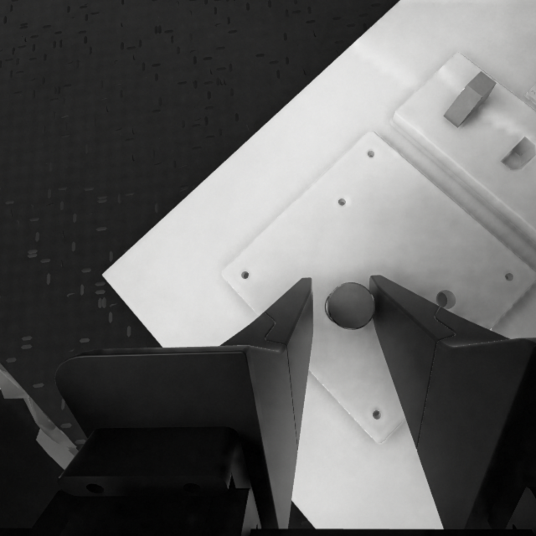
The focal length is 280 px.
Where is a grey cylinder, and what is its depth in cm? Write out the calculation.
Position in the image: (358, 312)
Edge pixels: (334, 289), (368, 323)
Size in the image = √((368 − 334)² + (323 − 289)²) = 48 px
Real size ≈ 1.6 cm
Distance = focal length × real size ÷ size in the image = 280 × 1.6 ÷ 48 = 9.3 cm
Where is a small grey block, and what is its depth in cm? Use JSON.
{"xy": [481, 86], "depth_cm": 13.0}
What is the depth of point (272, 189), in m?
0.15
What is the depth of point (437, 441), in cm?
6.4
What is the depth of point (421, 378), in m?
0.07
